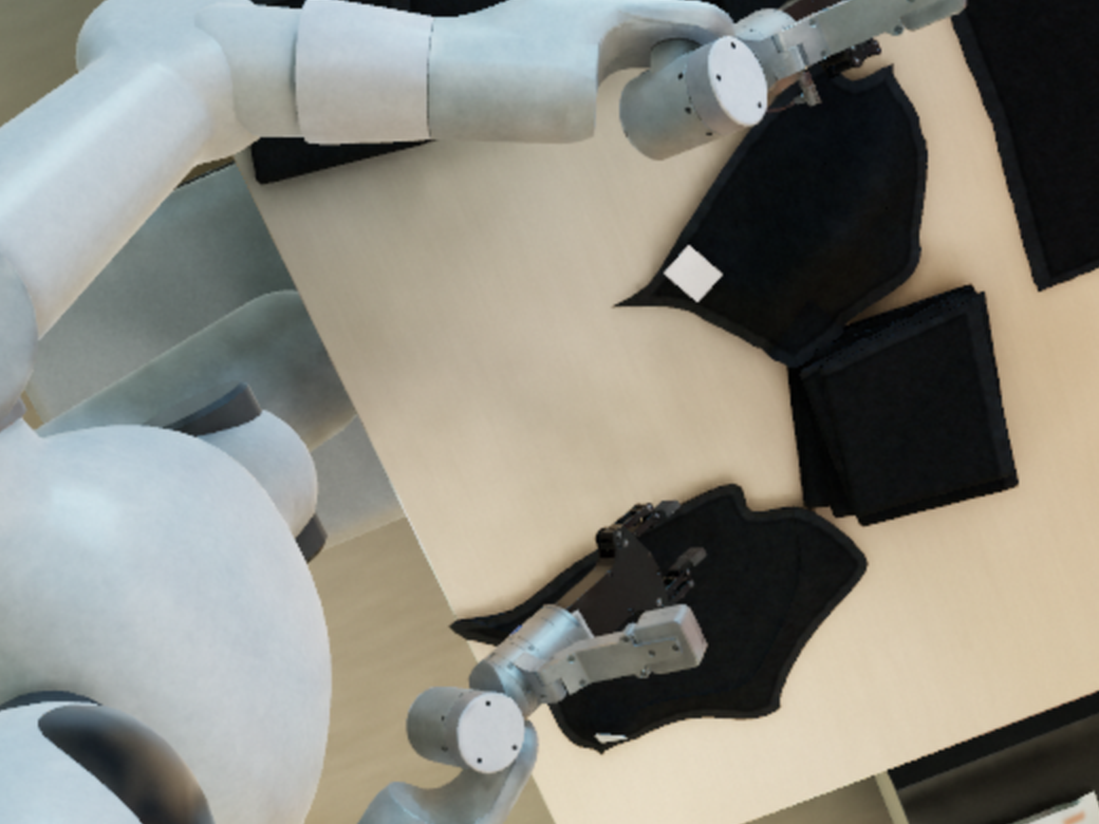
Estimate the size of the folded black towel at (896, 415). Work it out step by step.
Actual size ~ 15.3 cm
Edge pixels: (826, 442), (995, 379)
Size in the image = sqrt((995 - 826)**2 + (442 - 379)**2) = 180 px
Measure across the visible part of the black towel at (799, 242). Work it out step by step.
Actual size ~ 24.8 cm
Edge pixels: (729, 333), (910, 99)
Size in the image = sqrt((910 - 729)**2 + (333 - 99)**2) = 296 px
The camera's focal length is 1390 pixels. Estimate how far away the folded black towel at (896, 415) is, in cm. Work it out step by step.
Distance from the camera = focal length * actual size / size in the image = 1390 * 15.3 / 180 = 118.2 cm
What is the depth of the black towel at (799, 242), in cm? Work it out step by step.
Distance from the camera = focal length * actual size / size in the image = 1390 * 24.8 / 296 = 116.5 cm
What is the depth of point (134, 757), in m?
0.538
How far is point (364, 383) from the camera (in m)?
1.224
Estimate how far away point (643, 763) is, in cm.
133.5
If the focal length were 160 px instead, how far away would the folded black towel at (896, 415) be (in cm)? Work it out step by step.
Distance from the camera = focal length * actual size / size in the image = 160 * 15.3 / 180 = 13.6 cm
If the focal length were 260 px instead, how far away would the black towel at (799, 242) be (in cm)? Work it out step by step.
Distance from the camera = focal length * actual size / size in the image = 260 * 24.8 / 296 = 21.8 cm
